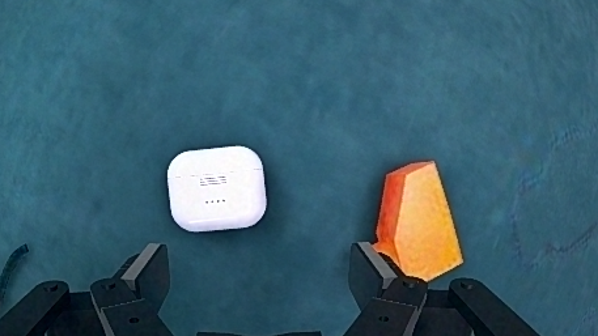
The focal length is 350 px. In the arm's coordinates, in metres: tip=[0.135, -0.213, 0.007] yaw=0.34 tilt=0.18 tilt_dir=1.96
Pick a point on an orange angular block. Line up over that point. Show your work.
Orange angular block: at (418, 245)
Going straight down, the gripper lands at: (260, 239)
Gap right in the image ≈ 0.086 m
Gap up in the image ≈ -0.001 m
Image right, in the arm's axes = (cos(yaw), sin(yaw)) = (cos(0.34), sin(0.34)) = (0.943, 0.333)
Image up, in the arm's axes = (-sin(yaw), cos(yaw)) = (-0.333, 0.943)
Move = gap right × image right + gap up × image up = 0.086 × (0.943, 0.333) + (-0.001) × (-0.333, 0.943) = (0.081, 0.028) m
Goal = tip + move = (0.135, -0.213) + (0.081, 0.028) = (0.216, -0.185) m
Distance to move = √(0.081² + 0.028²) = 0.086 m
Lined up to begin with (within 0.02 m)? 0.086 ≥ 0.02, so no
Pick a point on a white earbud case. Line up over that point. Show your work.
White earbud case: at (221, 187)
Going straight down, the gripper lands at: (260, 239)
Gap right in the image ≈ -0.020 m
Gap up in the image ≈ 0.031 m
Image right, in the arm's axes = (cos(yaw), sin(yaw)) = (cos(0.34), sin(0.34)) = (0.943, 0.333)
Image up, in the arm's axes = (-sin(yaw), cos(yaw)) = (-0.333, 0.943)
Move = gap right × image right + gap up × image up = -0.020 × (0.943, 0.333) + 0.031 × (-0.333, 0.943) = (-0.029, 0.023) m
Goal = tip + move = (0.135, -0.213) + (-0.029, 0.023) = (0.106, -0.190) m
Distance to move = √((-0.029)² + 0.023²) = 0.037 m
Lined up to begin with (within 0.02 m)? 0.037 ≥ 0.02, so no
